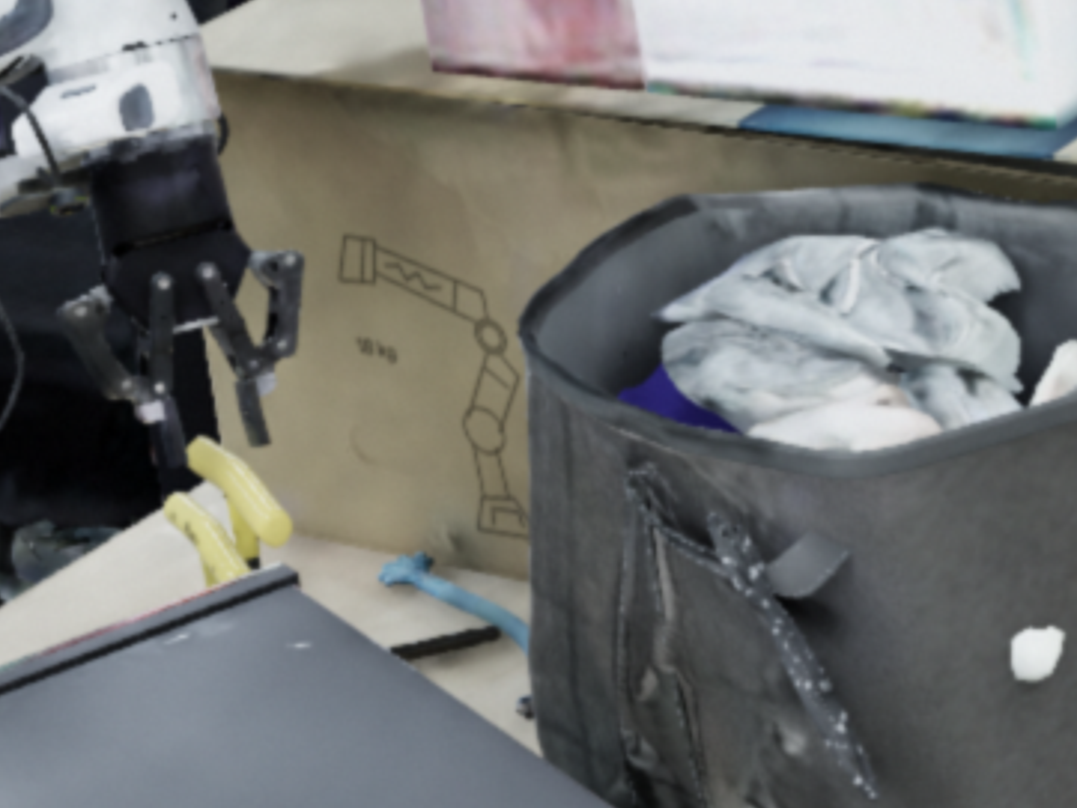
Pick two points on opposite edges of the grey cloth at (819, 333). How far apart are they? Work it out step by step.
Real size ≈ 19.0 cm
Opposite edges: (665, 338), (1014, 328)
Size in pixels = √((1014 - 665)² + (338 - 328)²) = 349 px
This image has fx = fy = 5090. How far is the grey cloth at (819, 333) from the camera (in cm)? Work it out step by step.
Distance from the camera = focal length × real size / size in pixels = 5090 × 19.0 / 349 = 277.1 cm
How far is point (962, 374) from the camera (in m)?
2.676
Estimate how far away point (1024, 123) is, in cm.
274.4
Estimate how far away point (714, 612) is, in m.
2.579
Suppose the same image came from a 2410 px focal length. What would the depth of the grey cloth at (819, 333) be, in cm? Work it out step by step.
Distance from the camera = focal length × real size / size in pixels = 2410 × 19.0 / 349 = 131.2 cm
